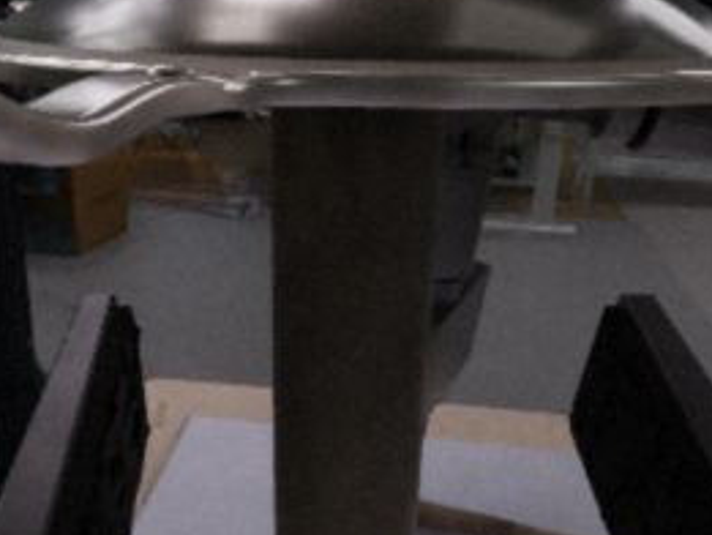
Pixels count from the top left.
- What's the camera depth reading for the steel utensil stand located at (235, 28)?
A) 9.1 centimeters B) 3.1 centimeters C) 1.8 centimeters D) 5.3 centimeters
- D)
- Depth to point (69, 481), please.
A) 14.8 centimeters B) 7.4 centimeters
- B)
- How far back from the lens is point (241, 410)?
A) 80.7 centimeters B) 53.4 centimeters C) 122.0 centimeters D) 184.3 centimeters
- A)
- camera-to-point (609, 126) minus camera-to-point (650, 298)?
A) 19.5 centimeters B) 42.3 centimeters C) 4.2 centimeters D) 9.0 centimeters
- B)
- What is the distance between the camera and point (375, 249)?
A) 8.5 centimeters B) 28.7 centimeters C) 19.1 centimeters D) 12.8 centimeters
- A)
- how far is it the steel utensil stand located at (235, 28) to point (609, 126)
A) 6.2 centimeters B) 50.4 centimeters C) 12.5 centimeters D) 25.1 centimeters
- B)
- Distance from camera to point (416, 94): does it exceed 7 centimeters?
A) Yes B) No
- B)
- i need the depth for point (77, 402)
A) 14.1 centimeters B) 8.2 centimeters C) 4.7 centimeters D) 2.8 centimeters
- B)
